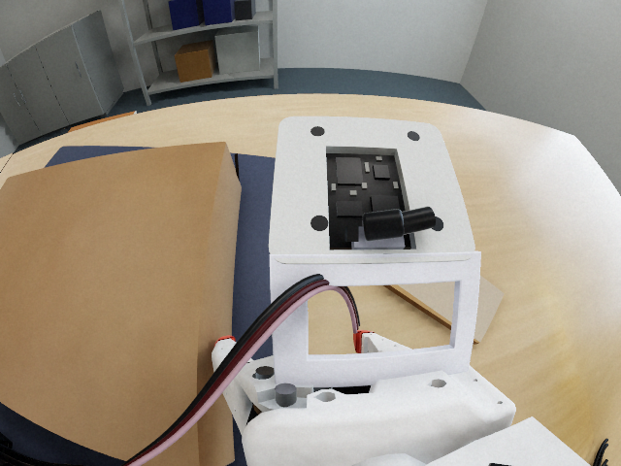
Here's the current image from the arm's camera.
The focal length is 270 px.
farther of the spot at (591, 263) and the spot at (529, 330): the spot at (591, 263)
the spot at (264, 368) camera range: 6.1 cm
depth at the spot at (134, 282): 12.1 cm
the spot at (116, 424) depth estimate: 8.0 cm
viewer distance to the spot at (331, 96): 33.3 cm
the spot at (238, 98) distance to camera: 32.3 cm
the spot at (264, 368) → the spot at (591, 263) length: 38.0 cm
